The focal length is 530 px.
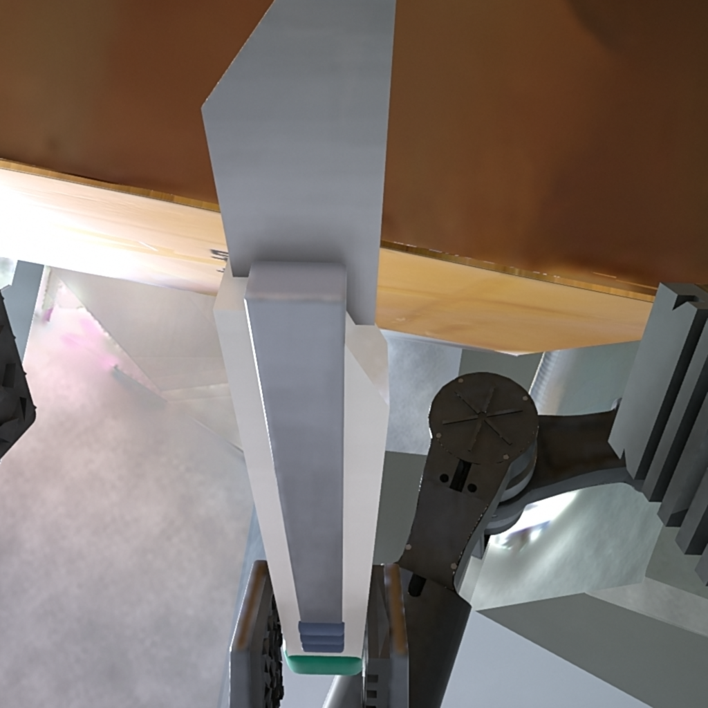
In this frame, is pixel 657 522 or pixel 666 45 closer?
pixel 666 45

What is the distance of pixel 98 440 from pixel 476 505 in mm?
1127

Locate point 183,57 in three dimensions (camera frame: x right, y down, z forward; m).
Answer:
(-0.158, -0.275, 0.492)

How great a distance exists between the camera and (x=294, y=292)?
47 millimetres

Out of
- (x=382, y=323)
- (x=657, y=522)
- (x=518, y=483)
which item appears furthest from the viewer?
(x=657, y=522)

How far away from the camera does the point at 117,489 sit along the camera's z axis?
1.215 metres

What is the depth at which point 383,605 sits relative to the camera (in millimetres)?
107

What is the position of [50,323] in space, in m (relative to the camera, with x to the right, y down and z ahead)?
(-0.729, -0.074, 1.277)

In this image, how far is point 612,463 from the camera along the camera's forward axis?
0.393 metres

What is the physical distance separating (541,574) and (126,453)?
3.435ft

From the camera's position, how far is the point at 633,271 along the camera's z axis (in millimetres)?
548

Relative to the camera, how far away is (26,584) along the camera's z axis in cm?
121.5

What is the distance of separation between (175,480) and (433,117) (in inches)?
38.61

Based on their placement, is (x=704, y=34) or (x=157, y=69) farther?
(x=704, y=34)

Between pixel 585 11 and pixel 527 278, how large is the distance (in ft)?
0.945

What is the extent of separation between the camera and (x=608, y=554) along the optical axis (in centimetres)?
152.1

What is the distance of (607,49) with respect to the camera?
556 mm
